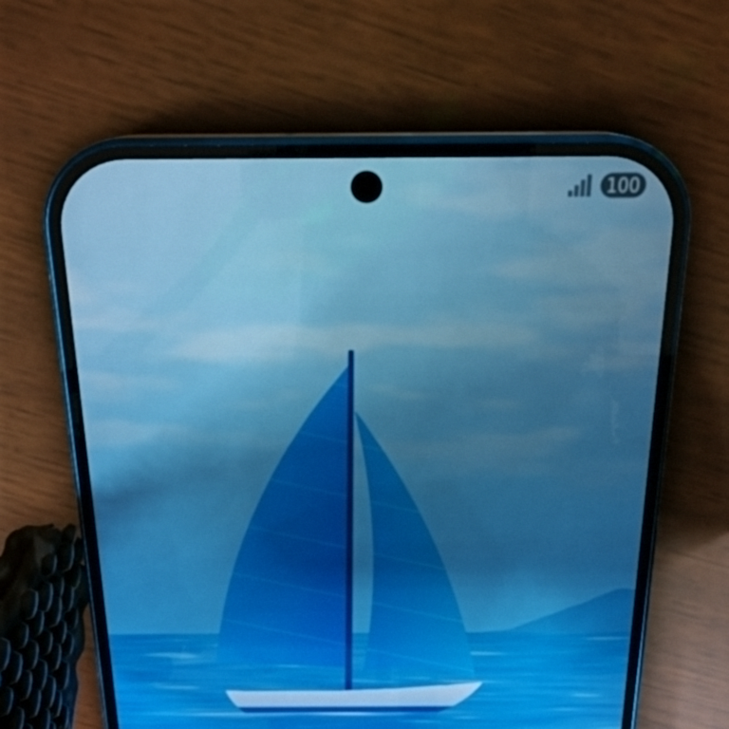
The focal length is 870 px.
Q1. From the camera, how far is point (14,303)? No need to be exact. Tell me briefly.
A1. The depth of point (14,303) is 11 centimeters.

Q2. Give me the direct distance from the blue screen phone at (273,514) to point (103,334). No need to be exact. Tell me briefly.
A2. Point (103,334) lies at a distance from the blue screen phone at (273,514) of about 3 centimeters.

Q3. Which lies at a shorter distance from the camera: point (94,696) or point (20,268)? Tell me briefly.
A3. Comparing how far point (94,696) and point (20,268) are from the camera, the nearer is point (20,268).

